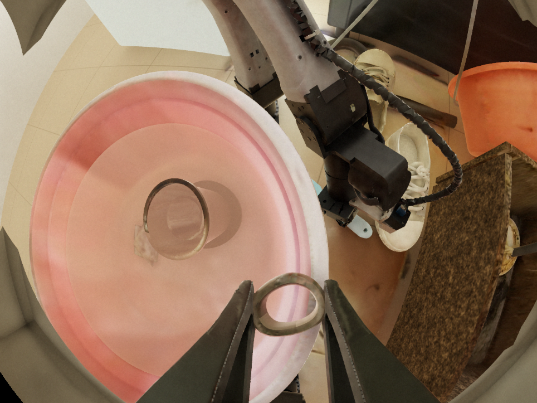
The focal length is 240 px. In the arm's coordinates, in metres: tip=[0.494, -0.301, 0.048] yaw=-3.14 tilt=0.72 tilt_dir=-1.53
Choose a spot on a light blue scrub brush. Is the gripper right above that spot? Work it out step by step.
Light blue scrub brush: pixel (360, 226)
Going straight down, the gripper lands at: (291, 273)
Offset right in the image ~ 0.125 m
Offset up in the image ~ 0.038 m
Image right, in the arm's axes = (cos(yaw), sin(yaw)) = (cos(-3.14), sin(-3.14)) = (-1.000, -0.002)
Image up, in the arm's axes = (-sin(yaw), cos(yaw)) = (0.002, -1.000)
Move = offset right * image right + offset up * image up = 0.125 * (-1.000, -0.002) + 0.038 * (0.002, -1.000) = (-0.125, -0.038) m
Goal = tip + move = (0.494, -0.301) + (-0.125, -0.038) = (0.369, -0.339) m
Distance to move = sqrt((-0.125)**2 + (-0.038)**2) = 0.131 m
Lined up (within 0.02 m)? 0.131 >= 0.02, so no
